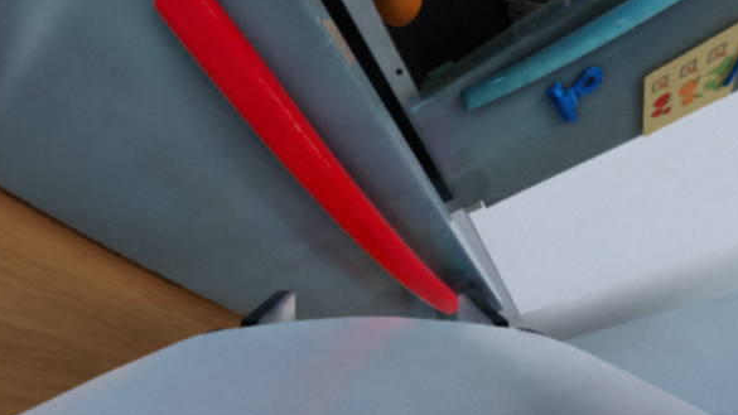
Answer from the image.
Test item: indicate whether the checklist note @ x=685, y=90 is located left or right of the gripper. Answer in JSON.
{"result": "right"}
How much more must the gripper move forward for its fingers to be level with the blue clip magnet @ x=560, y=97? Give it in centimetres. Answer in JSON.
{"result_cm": 11.2}
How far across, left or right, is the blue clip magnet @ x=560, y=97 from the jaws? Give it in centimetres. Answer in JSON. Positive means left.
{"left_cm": -17.6}
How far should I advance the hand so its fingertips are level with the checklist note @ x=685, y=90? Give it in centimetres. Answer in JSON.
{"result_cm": 12.0}
